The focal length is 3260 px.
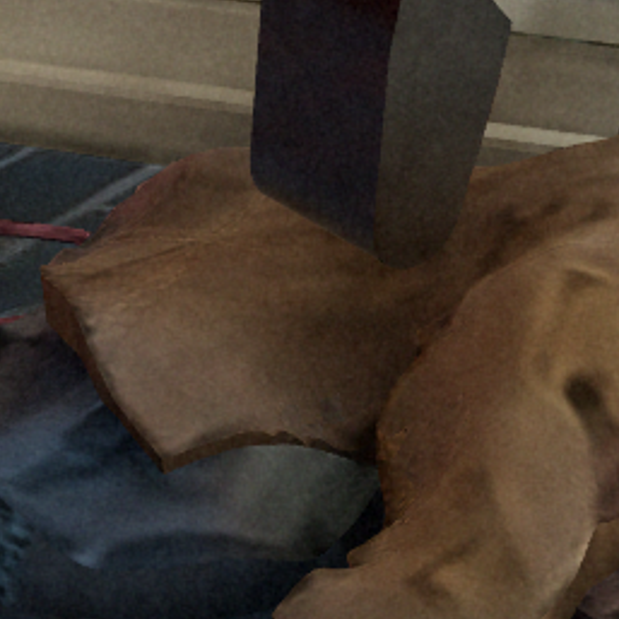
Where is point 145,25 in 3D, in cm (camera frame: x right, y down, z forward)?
(-4.3, -7.4, 86.0)

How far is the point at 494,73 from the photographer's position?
0.558m

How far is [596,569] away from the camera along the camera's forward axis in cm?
54.0

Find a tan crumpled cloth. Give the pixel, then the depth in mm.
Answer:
(528, 374), 550 mm

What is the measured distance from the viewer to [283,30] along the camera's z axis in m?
0.559

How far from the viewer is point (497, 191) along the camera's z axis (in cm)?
61.4

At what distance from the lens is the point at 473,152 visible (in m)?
0.563

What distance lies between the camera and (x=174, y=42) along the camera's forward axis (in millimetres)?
857

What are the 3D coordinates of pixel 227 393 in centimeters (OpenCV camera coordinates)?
(-1.5, 1.5, 58.3)

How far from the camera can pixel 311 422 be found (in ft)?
1.936

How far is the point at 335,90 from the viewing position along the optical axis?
0.552 metres
